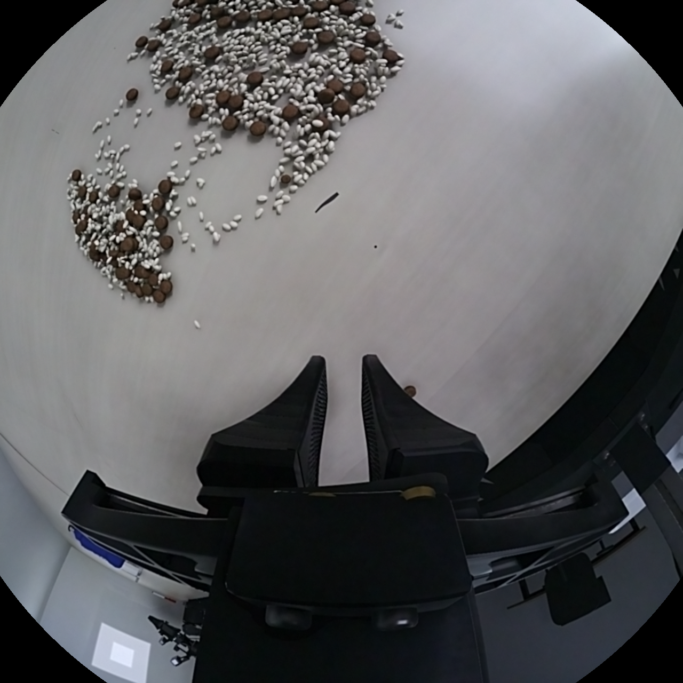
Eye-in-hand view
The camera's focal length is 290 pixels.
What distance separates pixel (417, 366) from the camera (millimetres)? 160 millimetres
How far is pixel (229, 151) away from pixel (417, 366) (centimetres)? 15.1 centimetres
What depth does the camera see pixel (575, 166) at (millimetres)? 100 millimetres
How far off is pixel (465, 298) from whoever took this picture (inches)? 5.5 inches
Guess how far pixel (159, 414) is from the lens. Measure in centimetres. 18.2 centimetres
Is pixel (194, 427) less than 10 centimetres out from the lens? no
